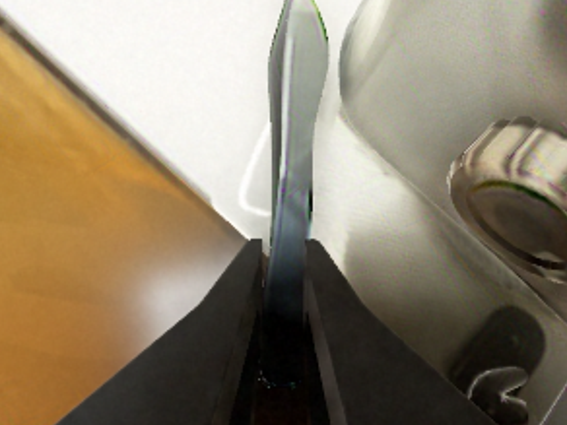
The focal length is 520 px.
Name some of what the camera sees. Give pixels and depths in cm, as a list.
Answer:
- metal tweezers (294, 218): 12.2 cm
- round machine dial (534, 210): 8.4 cm

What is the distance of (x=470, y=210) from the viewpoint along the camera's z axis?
0.313ft

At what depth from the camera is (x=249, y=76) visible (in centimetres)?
13.6

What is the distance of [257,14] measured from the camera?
0.461 ft

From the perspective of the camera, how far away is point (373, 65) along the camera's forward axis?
0.382 ft

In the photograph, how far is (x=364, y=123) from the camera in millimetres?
131

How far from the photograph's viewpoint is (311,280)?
3.63 inches

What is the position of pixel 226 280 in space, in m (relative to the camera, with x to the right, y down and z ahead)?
(-0.010, 0.011, 0.091)

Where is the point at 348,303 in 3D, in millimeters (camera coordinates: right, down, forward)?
(10, 14, 83)

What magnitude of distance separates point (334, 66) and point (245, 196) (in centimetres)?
4.4

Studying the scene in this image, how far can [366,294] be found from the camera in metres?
0.127

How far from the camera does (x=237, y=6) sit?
141 millimetres

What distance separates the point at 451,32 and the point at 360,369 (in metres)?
0.060
